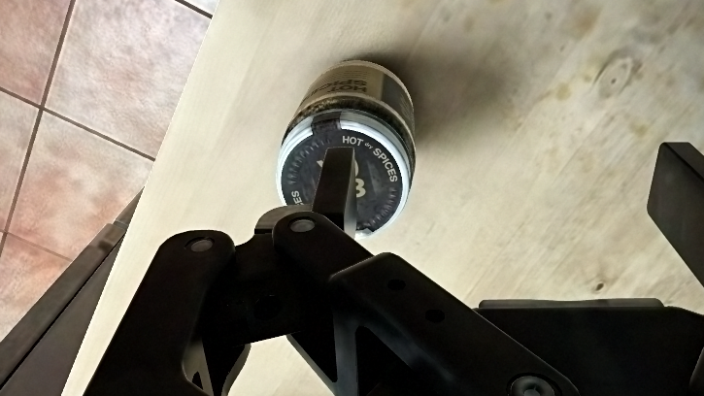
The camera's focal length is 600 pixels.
Question: Need to know if the point at (191, 54) is further from the camera than the point at (306, 249). (yes/no)
Answer: Yes.

Question: In this photo, does the point at (556, 173) lie less than 20 cm from the point the shot was taken from? (yes/no)
Answer: No.

Question: I'm trying to figure out if the point at (8, 233) or the point at (156, 384) is closer to the camera. Which?
Answer: It's the point at (156, 384).

Question: The point at (65, 36) or the point at (445, 153): which one is nearer the camera?
Answer: That's the point at (445, 153).

